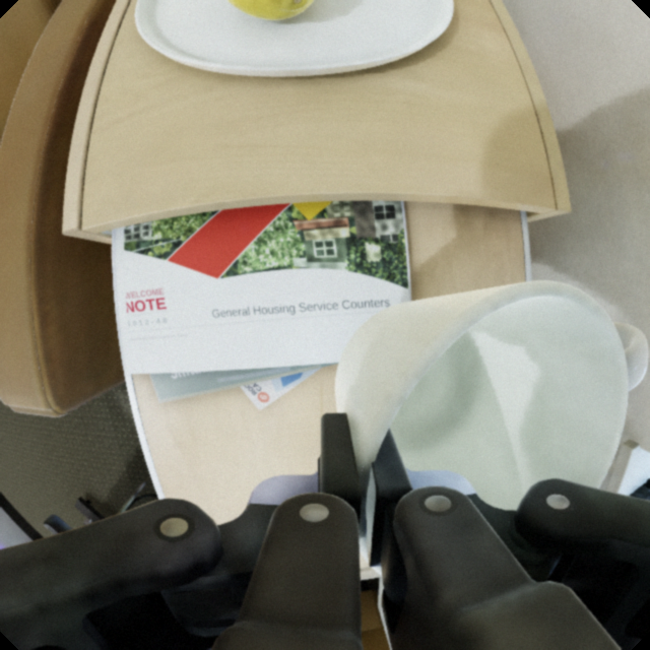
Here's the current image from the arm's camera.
camera-to-card at [272, 387] distance:
21.6 cm
distance from camera to the flat grey-green rectangle at [188, 386]:
20.8 cm
depth of point [538, 63]:
22.9 cm
the flat grey-green rectangle at [188, 386] ↔ the card at [272, 387] distance:
6.3 cm
farther item, point [59, 193] vs point [353, 30]:
point [59, 193]
nearer to lens (point [98, 485] / point [494, 45]):
point [494, 45]
measured depth of point [68, 385]:
23.5 cm
point [177, 396] depth from viewpoint:
20.8 cm
